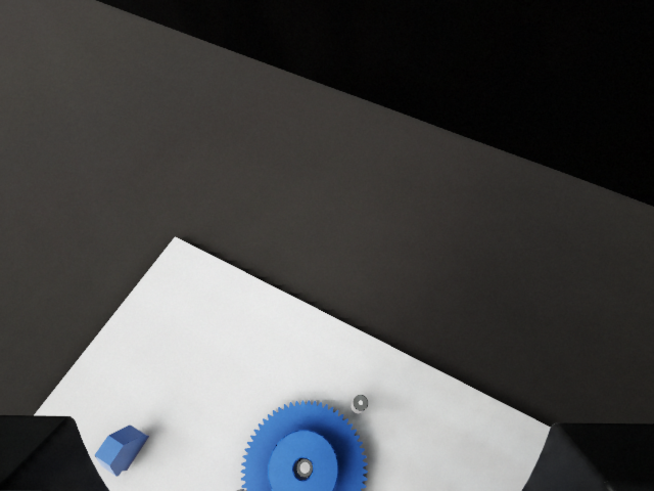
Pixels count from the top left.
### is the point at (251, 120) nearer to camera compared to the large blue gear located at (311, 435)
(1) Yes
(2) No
(2)

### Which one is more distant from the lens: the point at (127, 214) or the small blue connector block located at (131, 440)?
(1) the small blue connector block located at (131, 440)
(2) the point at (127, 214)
(2)

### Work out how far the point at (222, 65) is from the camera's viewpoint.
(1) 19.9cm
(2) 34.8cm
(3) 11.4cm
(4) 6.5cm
(2)

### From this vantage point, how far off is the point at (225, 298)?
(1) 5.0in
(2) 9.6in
(2)

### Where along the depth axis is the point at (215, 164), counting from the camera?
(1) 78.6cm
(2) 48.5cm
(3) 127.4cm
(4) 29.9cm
(4)

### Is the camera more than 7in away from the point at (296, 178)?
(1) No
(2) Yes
(2)

